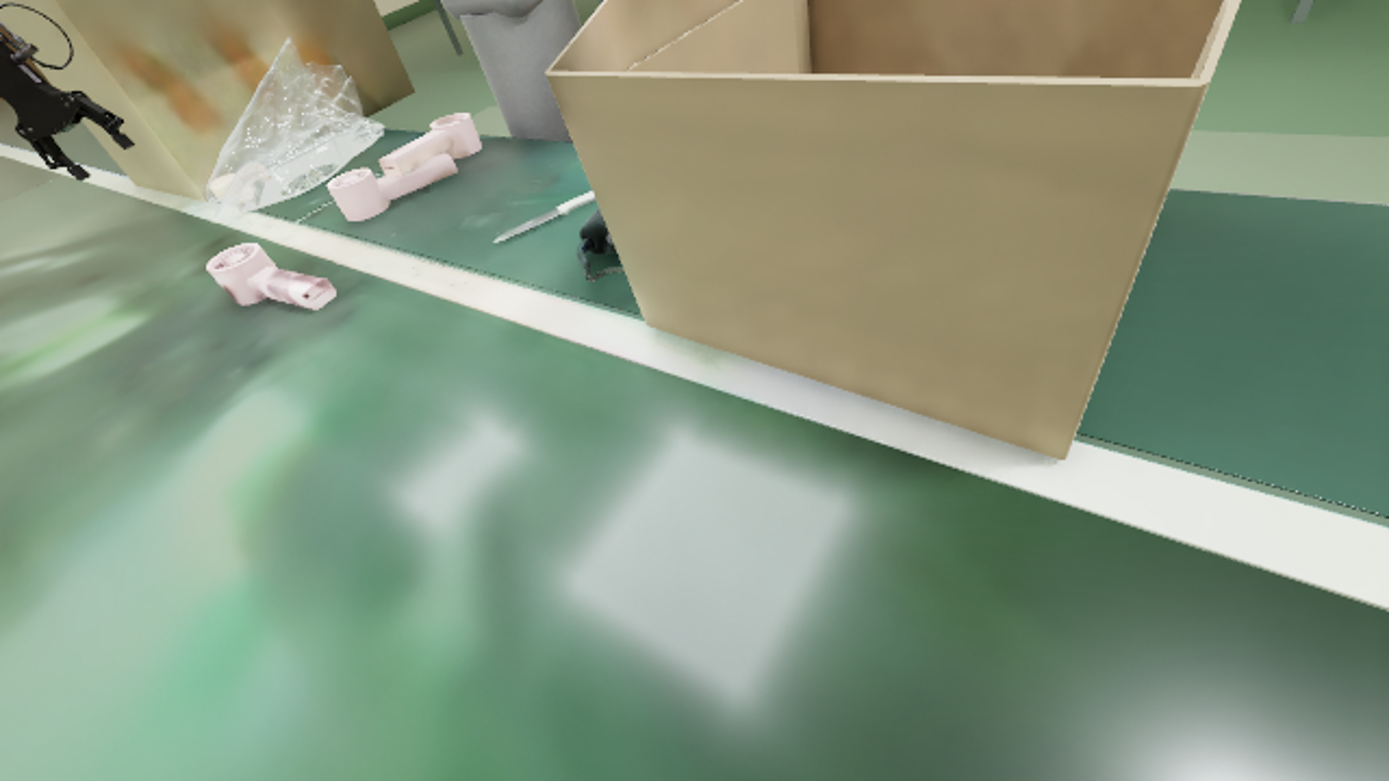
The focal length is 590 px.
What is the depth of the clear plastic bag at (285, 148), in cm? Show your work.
Actual span ≈ 18.2 cm
Edge pixels: (238, 121), (332, 175)
Span in pixels = √((332 − 238)² + (175 − 121)²) = 108 px
Depth = focal length × actual span ÷ span in pixels = 590 × 18.2 ÷ 108 = 99.4 cm
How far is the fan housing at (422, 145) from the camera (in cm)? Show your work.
Actual span ≈ 15.1 cm
Edge pixels: (379, 158), (477, 130)
Span in pixels = √((477 − 379)² + (158 − 130)²) = 102 px
Depth = focal length × actual span ÷ span in pixels = 590 × 15.1 ÷ 102 = 87.3 cm
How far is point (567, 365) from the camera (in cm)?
49.8
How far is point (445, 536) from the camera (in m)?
0.395
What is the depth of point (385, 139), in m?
1.063
